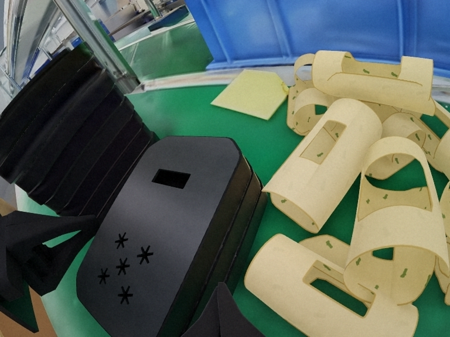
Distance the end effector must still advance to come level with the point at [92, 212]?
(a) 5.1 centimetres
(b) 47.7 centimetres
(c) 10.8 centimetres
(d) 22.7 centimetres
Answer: c
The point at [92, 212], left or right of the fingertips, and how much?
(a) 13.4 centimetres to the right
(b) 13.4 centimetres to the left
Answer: b
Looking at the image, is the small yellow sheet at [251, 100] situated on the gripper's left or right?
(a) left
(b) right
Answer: b
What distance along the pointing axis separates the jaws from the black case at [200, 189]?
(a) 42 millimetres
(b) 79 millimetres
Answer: a
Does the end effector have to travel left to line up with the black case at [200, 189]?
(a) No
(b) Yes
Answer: b
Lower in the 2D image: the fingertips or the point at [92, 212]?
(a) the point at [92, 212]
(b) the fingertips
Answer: b
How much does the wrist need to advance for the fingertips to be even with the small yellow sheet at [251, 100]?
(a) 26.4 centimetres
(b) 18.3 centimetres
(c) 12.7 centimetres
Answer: b
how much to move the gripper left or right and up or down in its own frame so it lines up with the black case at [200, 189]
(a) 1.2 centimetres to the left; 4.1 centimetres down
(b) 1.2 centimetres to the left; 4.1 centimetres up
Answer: b
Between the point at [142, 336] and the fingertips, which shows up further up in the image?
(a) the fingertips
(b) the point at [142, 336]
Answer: a
